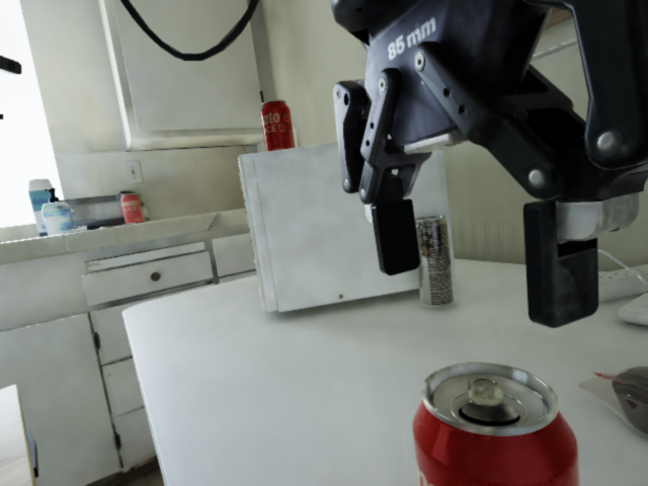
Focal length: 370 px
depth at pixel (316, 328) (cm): 61.4
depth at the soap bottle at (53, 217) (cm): 133.4
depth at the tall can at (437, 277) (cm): 62.1
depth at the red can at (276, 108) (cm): 77.4
